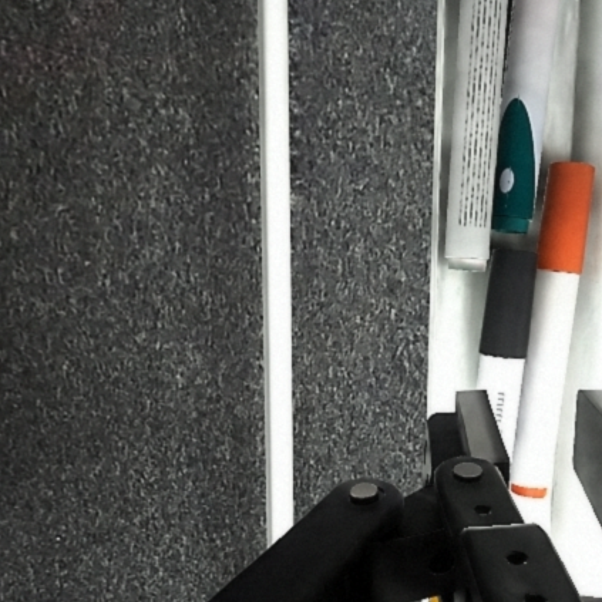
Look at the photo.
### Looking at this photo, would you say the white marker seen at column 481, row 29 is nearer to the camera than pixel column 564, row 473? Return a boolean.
True

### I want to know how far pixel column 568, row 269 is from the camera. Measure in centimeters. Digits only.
26

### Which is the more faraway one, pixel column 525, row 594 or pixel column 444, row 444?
pixel column 444, row 444

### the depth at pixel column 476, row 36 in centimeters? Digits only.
25

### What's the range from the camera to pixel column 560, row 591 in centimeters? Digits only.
8

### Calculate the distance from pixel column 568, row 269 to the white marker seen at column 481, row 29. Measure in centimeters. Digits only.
9

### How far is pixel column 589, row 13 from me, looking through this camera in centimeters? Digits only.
28

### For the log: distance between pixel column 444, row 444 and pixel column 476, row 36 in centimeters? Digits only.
17

